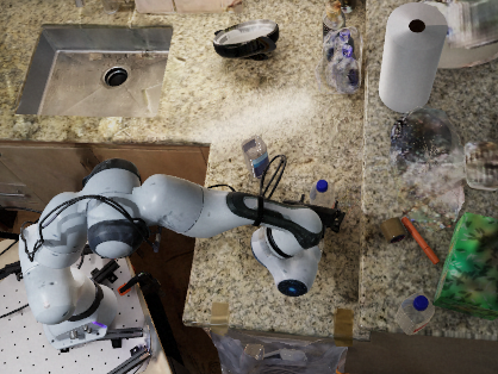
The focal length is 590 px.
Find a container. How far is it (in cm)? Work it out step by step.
Position in the image: (490, 160)
Opposite edges: (484, 142), (487, 190)
Apparent size = √((487 − 484)² + (190 − 142)²) = 48 px
Actual size ≈ 12.8 cm
Distance = focal length × actual size / apparent size = 590 × 12.8 / 48 = 157.3 cm
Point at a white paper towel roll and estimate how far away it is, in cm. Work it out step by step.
Position in the image: (417, 60)
Opposite edges: (383, 50), (438, 64)
Apparent size = √((438 − 383)² + (64 − 50)²) = 57 px
Actual size ≈ 14.0 cm
Distance = focal length × actual size / apparent size = 590 × 14.0 / 57 = 144.9 cm
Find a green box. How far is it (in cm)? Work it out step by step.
Position in the image: (468, 278)
Opposite edges: (467, 314), (491, 218)
Apparent size = √((491 − 467)² + (314 − 218)²) = 99 px
Actual size ≈ 23.6 cm
Distance = focal length × actual size / apparent size = 590 × 23.6 / 99 = 140.6 cm
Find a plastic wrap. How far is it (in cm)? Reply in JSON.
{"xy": [431, 200], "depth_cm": 150.1}
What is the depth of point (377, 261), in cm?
149.3
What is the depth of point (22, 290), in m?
1.80
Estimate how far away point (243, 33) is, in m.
1.97
